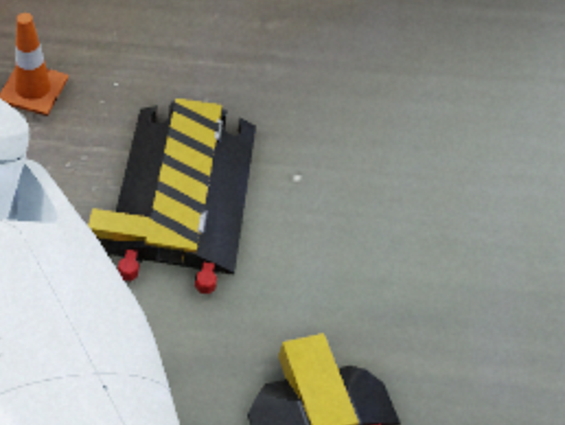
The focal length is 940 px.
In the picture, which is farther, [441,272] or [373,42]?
[373,42]

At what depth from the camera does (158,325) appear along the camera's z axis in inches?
23.88

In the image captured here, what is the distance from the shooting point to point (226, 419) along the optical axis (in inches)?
22.74

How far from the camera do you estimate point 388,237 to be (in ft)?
2.199

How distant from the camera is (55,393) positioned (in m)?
0.289

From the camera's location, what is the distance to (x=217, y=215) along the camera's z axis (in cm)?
64.4

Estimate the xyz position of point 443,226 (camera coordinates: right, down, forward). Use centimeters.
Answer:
(10.9, 1.0, 68.2)

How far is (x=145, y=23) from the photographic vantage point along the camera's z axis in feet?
2.488

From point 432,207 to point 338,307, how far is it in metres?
0.111

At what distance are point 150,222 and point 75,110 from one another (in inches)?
5.19

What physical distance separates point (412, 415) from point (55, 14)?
0.418 m

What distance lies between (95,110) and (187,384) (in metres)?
0.232

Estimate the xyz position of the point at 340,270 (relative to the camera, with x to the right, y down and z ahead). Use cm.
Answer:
(3.8, 3.9, 65.0)

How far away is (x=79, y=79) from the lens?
0.715 metres

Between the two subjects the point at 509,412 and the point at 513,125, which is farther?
the point at 513,125

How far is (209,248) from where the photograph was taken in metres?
0.627

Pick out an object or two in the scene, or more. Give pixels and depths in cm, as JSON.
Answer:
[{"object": "cable protector end cap", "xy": [312, 375], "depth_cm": 57.8}]
